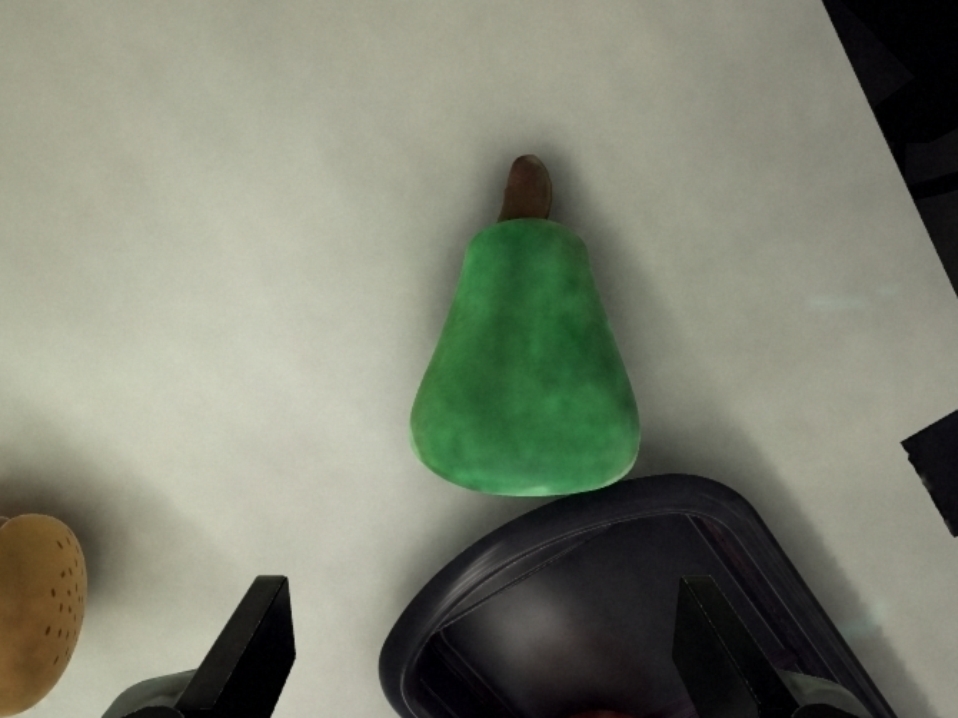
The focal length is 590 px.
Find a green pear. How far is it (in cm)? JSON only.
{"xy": [534, 349], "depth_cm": 15.2}
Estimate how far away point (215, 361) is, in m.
0.211
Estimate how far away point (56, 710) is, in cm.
27.2
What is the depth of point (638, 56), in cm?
17.4
